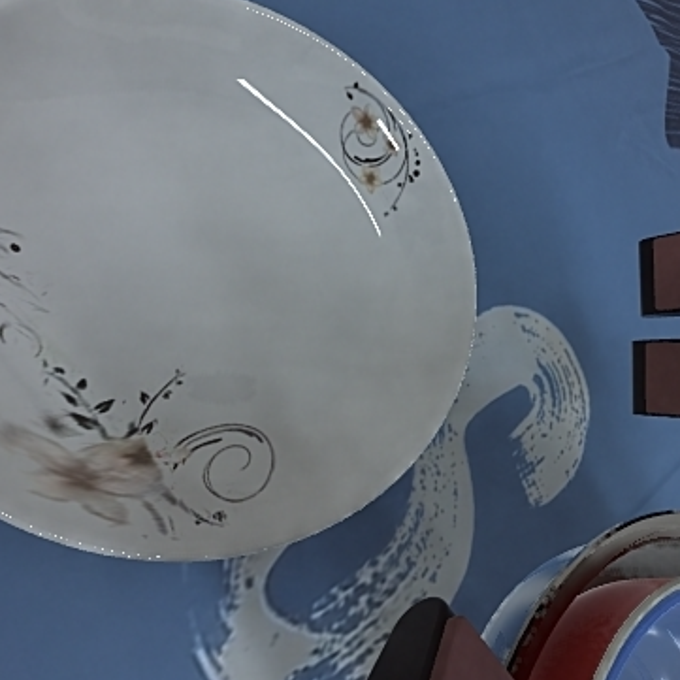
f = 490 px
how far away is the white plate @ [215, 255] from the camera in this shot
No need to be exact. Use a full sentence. Relative to the camera, the white plate @ [215, 255] sits at a depth of 0.18 m.
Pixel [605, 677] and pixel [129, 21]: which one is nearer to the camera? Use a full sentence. Between pixel [605, 677] and pixel [129, 21], the lens is nearest to pixel [605, 677].
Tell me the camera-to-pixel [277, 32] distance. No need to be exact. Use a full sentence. The camera sees pixel [277, 32] at a depth of 0.17 m.
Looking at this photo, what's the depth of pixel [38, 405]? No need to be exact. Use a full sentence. From the viewpoint of this photo, pixel [38, 405] is 0.15 m away.
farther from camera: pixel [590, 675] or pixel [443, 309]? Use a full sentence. Between pixel [590, 675] and pixel [443, 309], the more distant from the lens is pixel [443, 309].
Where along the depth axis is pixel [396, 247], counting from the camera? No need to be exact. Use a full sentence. The distance from the camera to pixel [396, 247] is 0.19 m.
